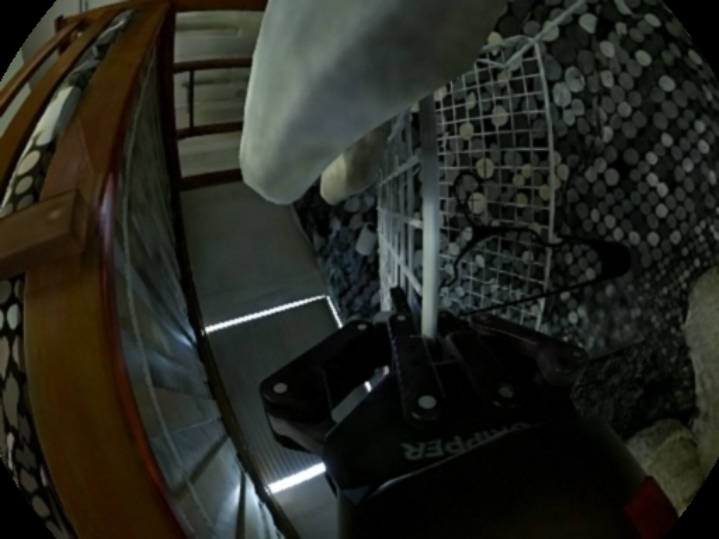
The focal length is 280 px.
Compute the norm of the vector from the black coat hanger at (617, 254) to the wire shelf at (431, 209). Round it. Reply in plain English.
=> Just about 0.31 metres.
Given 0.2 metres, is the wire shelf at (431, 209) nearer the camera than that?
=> yes
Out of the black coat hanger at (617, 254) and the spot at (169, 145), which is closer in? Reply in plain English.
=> The black coat hanger at (617, 254), it seems.
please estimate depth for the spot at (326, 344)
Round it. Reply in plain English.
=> That's 0.11 metres.
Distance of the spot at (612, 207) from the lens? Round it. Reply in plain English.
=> Maybe 0.32 metres.
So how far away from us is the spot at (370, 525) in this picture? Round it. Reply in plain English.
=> About 0.03 metres from the camera.
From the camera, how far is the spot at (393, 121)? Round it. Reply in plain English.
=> Roughly 0.17 metres from the viewpoint.
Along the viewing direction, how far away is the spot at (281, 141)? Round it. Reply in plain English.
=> I'd estimate 0.07 metres.
